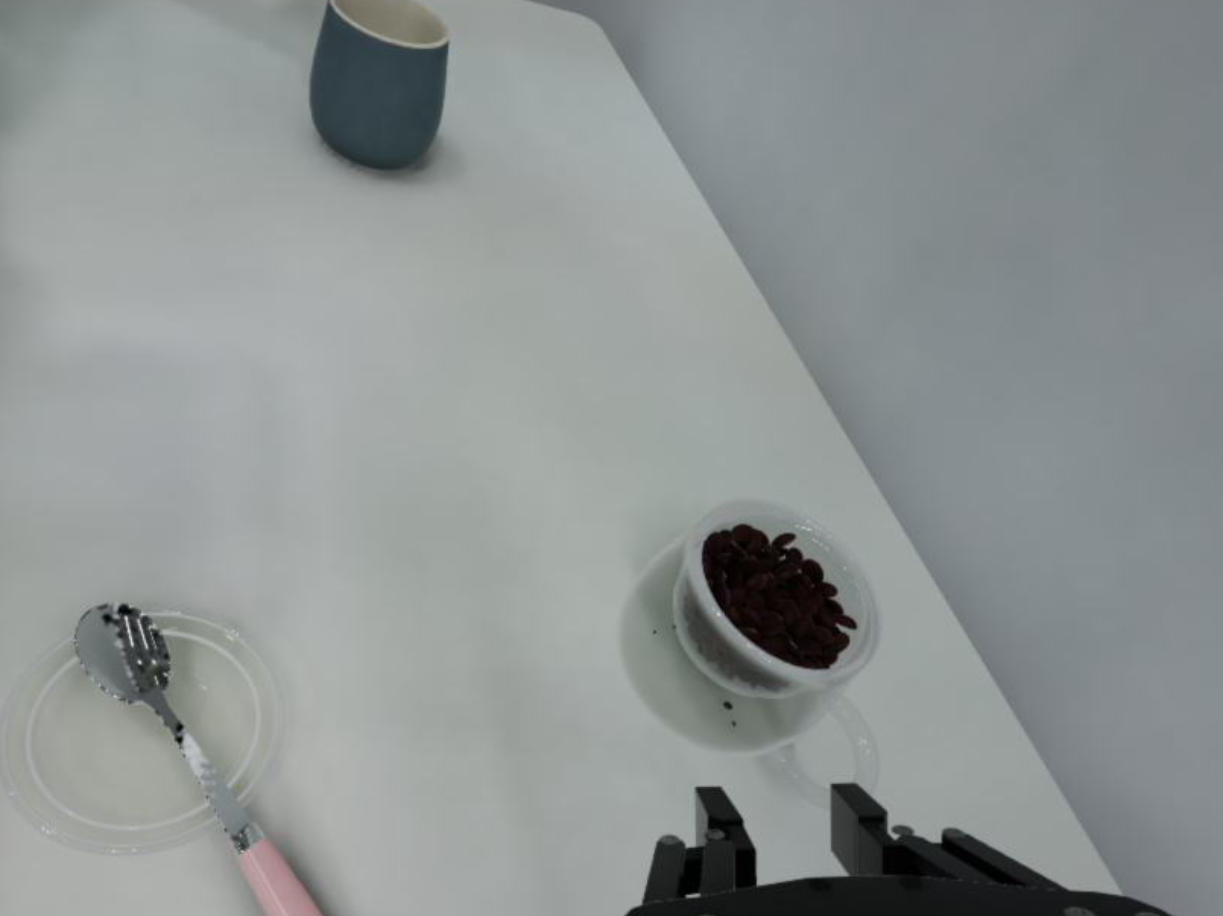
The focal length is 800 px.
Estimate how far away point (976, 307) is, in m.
0.49
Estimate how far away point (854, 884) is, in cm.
14.1
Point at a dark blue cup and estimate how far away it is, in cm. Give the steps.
Location: (369, 47)
Edges: (311, 66), (444, 88)
Apparent size = √((444 - 311)² + (88 - 66)²) = 135 px
Real size ≈ 8.8 cm
Depth = focal length × real size / apparent size = 800 × 8.8 / 135 = 52.1 cm
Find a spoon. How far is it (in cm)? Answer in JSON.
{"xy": [131, 660], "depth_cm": 28.6}
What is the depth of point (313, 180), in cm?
53.8
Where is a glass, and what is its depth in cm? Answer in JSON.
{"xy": [692, 632], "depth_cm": 32.8}
